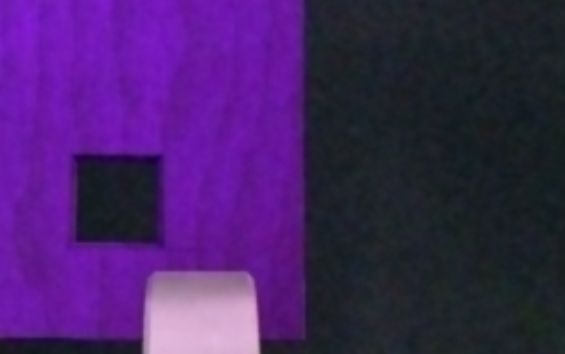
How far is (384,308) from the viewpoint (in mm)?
227

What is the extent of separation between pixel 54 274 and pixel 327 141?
0.239ft

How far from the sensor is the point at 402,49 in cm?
23.4

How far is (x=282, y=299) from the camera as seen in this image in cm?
17.3

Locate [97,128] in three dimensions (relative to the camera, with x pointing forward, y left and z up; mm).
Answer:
(173, 24, 6)

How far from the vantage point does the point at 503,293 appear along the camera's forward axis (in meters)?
0.230

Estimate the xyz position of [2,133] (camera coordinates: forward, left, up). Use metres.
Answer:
(0.172, 0.036, 0.006)

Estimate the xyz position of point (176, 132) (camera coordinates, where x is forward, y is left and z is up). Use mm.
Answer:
(174, 14, 6)

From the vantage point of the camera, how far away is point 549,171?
23.3 centimetres

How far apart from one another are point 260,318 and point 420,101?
0.240ft

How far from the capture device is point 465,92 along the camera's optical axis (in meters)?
0.234

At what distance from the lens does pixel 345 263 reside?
22.8 centimetres

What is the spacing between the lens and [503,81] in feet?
0.769

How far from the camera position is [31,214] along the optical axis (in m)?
0.171
